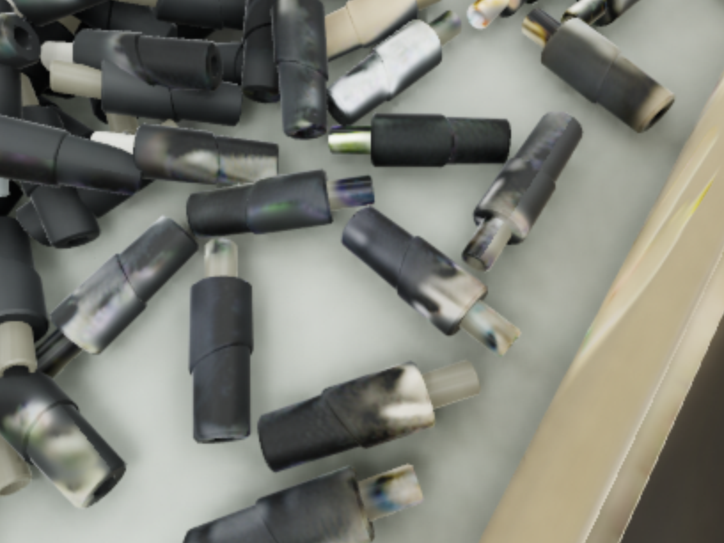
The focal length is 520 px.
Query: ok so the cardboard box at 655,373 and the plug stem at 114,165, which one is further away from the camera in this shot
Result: plug stem
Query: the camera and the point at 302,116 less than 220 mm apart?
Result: Yes
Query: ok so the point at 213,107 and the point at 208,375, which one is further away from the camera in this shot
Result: point at 213,107
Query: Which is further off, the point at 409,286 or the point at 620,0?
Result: point at 620,0
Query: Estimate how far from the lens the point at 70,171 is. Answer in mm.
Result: 149
